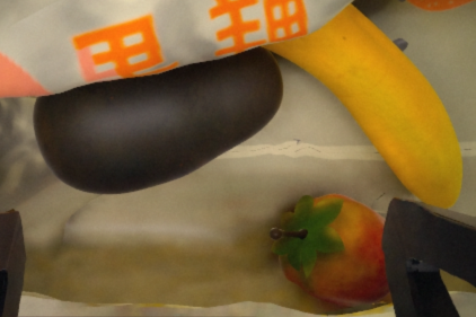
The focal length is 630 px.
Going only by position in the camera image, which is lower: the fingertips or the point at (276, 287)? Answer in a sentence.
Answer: The point at (276, 287) is lower in the camera image.
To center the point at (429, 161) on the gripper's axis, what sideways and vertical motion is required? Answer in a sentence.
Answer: To line the gripper up with the point at (429, 161) in its own frame, it should move 9.1 centimetres right and 2.9 centimetres down.
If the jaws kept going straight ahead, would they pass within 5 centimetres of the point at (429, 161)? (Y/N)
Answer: N
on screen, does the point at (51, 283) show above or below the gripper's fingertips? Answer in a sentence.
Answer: In the photo, the point at (51, 283) is below the gripper's fingertips.
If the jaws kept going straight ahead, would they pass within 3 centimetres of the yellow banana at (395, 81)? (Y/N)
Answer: N
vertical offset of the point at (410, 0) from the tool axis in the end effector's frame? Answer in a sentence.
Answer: In the end effector's frame, the vertical correction needed to align with the point at (410, 0) is 3.1 centimetres up.
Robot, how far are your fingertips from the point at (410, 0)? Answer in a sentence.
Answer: The point at (410, 0) is located 14.0 centimetres from the end effector's fingertips.
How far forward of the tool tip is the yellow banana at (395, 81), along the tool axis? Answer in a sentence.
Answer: Along the gripper's pointing direction, the yellow banana at (395, 81) lies ahead of the fingertips by 9.1 centimetres.
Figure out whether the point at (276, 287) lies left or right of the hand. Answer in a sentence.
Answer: The point at (276, 287) lies to the gripper's right.
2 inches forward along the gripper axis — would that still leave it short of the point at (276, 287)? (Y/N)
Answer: Y
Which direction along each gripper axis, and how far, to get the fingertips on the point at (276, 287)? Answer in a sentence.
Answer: Using the gripper's own axes, the move from the fingertips to the point at (276, 287) is 3.6 centimetres right, 9.5 centimetres down and 11.2 centimetres forward.
